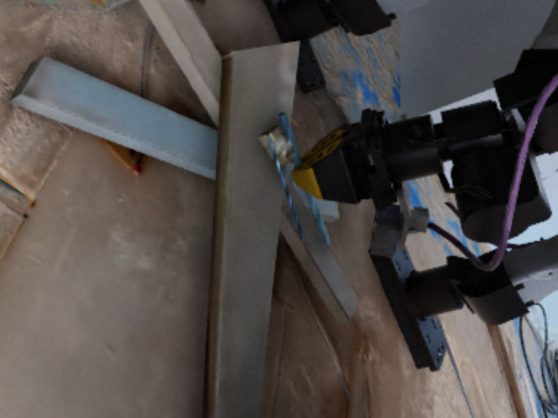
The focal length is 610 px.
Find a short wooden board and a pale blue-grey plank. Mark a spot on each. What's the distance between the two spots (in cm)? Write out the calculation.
Short wooden board: at (165, 11), depth ≈ 54.4 cm
Pale blue-grey plank: at (87, 107), depth ≈ 44.5 cm
Gap across the image ≈ 9.6 cm
Depth gap = 54.4 - 44.5 = 9.9 cm
Straight-line distance = √(gap across the image² + depth gap²) = √(9.6² + 9.9²) = 13.8 cm
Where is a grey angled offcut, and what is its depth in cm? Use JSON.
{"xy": [250, 258], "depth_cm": 51.8}
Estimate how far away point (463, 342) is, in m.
1.053
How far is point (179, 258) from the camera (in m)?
0.501
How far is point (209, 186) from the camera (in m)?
0.570
